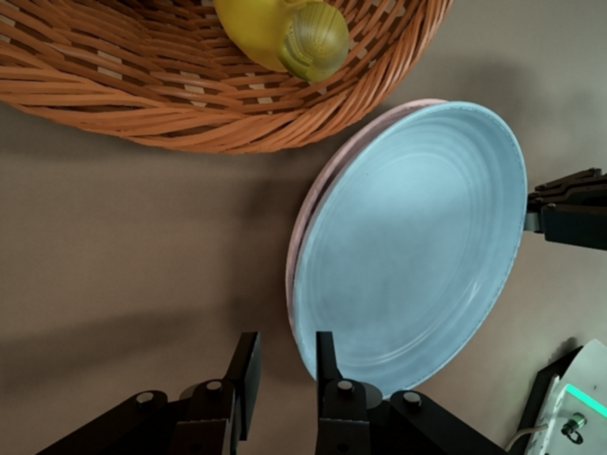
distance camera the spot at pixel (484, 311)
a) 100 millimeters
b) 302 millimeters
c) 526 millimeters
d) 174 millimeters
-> b
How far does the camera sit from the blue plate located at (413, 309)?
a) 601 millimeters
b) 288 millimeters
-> b
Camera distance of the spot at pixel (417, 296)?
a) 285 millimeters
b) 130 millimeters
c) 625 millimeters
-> a
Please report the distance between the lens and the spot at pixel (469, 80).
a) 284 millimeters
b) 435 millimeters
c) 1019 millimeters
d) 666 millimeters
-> a
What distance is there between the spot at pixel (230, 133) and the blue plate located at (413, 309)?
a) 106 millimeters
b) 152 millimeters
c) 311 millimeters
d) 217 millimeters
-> d
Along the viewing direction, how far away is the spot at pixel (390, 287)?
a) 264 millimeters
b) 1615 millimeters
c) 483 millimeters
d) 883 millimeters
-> a
